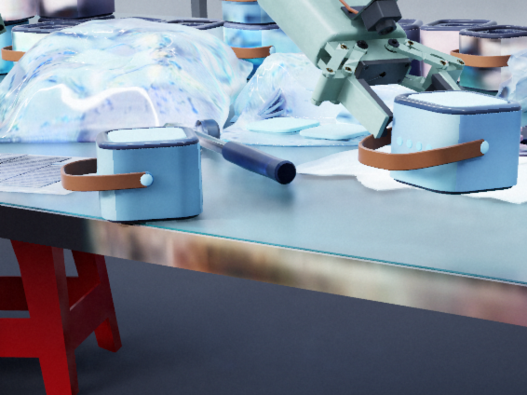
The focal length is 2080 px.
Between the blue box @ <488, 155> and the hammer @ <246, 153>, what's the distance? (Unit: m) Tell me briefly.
The vector from the blue box @ <488, 155> to the hammer @ <246, 153> has a length of 0.40 meters.
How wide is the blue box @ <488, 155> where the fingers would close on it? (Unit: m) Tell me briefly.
The real-world width of the blue box @ <488, 155> is close to 0.12 meters.
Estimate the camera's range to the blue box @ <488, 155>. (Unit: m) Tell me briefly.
Seen from the camera, the blue box @ <488, 155> lies at a depth of 1.65 meters.
